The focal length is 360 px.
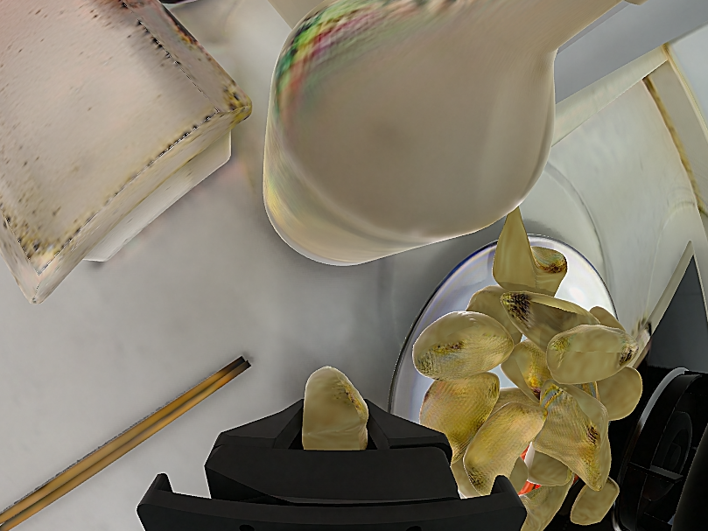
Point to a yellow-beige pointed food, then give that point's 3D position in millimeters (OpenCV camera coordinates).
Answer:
(527, 265), at (97, -1, 189)

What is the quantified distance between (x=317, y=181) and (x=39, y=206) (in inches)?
4.55

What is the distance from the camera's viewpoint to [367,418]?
0.14m

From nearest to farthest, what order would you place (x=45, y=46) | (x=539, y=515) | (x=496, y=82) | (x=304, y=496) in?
1. (x=496, y=82)
2. (x=304, y=496)
3. (x=45, y=46)
4. (x=539, y=515)

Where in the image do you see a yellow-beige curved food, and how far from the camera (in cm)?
(571, 430), 16.0 cm

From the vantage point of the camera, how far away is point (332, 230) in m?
0.11

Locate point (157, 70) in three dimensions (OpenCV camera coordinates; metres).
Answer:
(-0.079, -0.080, 0.118)

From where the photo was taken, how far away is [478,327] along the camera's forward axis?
0.17 meters

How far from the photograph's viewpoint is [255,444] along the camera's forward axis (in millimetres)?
95

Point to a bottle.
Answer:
[438,118]

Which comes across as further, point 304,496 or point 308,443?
point 308,443

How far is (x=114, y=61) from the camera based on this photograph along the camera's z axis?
0.371 feet

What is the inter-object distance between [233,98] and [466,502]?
0.514ft

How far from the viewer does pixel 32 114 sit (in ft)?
0.34

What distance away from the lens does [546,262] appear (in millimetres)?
193

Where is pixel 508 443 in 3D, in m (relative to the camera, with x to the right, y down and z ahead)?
(0.082, 0.092, 0.164)

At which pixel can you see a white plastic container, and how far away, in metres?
[40, 108], 0.104 metres

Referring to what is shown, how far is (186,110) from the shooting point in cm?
12.1

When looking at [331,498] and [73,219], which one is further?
[73,219]

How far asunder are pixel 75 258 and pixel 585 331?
9.41 inches

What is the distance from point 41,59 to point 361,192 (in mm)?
164
